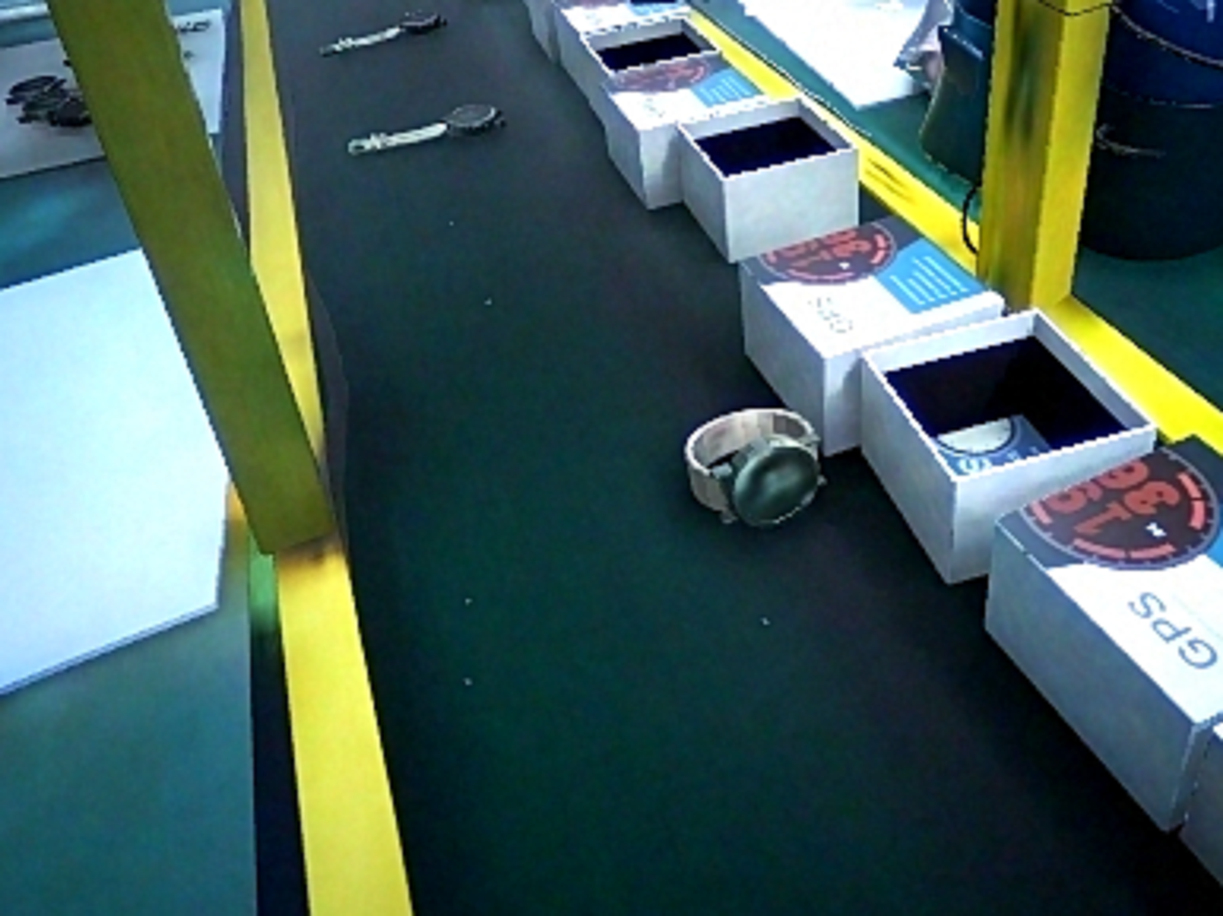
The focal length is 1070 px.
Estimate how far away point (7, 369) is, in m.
0.66
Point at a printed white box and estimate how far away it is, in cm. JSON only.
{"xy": [641, 150], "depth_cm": 74.3}
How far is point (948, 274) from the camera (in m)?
0.55
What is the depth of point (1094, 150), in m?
0.63
